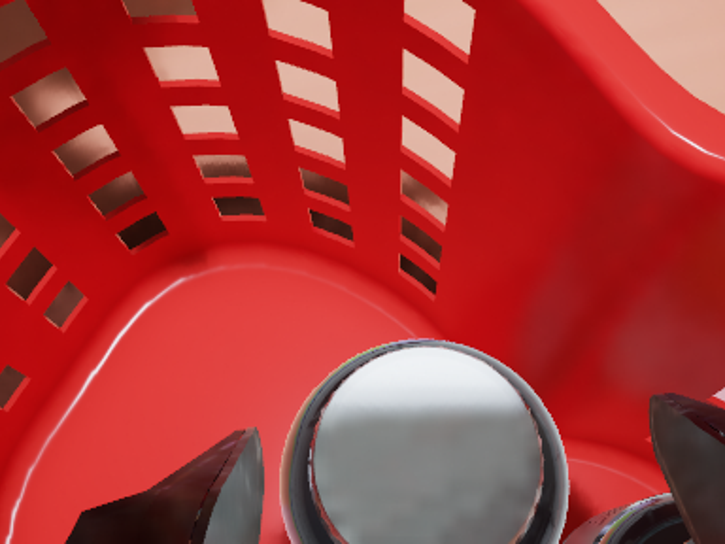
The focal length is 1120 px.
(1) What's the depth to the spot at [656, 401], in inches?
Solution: 5.2 inches or so.
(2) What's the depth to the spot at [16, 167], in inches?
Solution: 7.0 inches or so.
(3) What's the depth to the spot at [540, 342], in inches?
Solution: 7.1 inches or so.
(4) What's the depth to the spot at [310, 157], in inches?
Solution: 7.6 inches or so.
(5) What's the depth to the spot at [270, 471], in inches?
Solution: 9.0 inches or so.
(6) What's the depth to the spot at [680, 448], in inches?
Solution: 4.8 inches or so.
